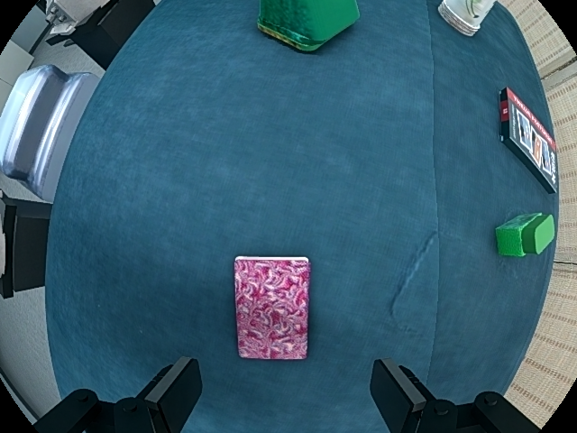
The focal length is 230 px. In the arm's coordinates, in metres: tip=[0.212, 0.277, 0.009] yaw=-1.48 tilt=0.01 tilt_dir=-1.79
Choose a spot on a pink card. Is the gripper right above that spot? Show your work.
Pink card: pixel (259, 310)
Where the gripper would land: (286, 317)
Offset right in the image ≈ -0.021 m
Offset up in the image ≈ 0.006 m
Image right, in the arm's axes = (cos(yaw), sin(yaw)) = (cos(-1.48), sin(-1.48)) = (0.091, -0.996)
Image up, in the arm's axes = (-sin(yaw), cos(yaw)) = (0.996, 0.091)
Move = offset right × image right + offset up × image up = -0.021 × (0.091, -0.996) + 0.006 × (0.996, 0.091) = (0.004, 0.021) m
Target = tip + move = (0.212, 0.277) + (0.004, 0.021) = (0.216, 0.298) m
Distance to move = √(0.004² + 0.021²) = 0.021 m
Lined up (within 0.02 m)? 0.021 ≥ 0.02, so no
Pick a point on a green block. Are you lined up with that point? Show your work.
Green block: pixel (509, 240)
Where the gripper would land: (286, 317)
Offset right in the image ≈ 0.234 m
Offset up in the image ≈ 0.055 m
Image right, in the arm's axes = (cos(yaw), sin(yaw)) = (cos(-1.48), sin(-1.48)) = (0.091, -0.996)
Image up, in the arm's axes = (-sin(yaw), cos(yaw)) = (0.996, 0.091)
Move = offset right × image right + offset up × image up = 0.234 × (0.091, -0.996) + 0.055 × (0.996, 0.091) = (0.076, -0.228) m
Target = tip + move = (0.212, 0.277) + (0.076, -0.228) = (0.288, 0.049) m
Distance to move = √(0.076² + (-0.228)²) = 0.240 m
Lined up (within 0.02 m)? 0.240 ≥ 0.02, so no
